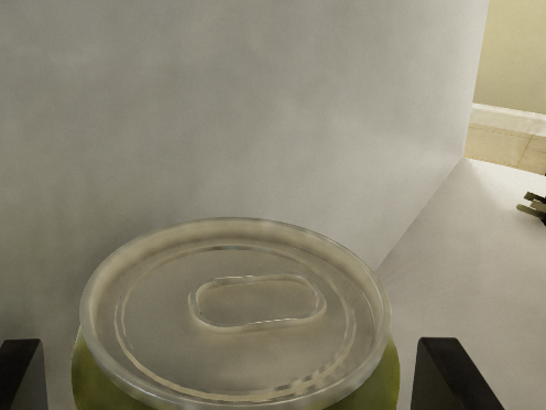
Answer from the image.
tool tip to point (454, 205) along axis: 11.8 inches
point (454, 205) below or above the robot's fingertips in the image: above
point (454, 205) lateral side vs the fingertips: right
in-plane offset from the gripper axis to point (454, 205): right by 7.0 inches and down by 3.5 inches
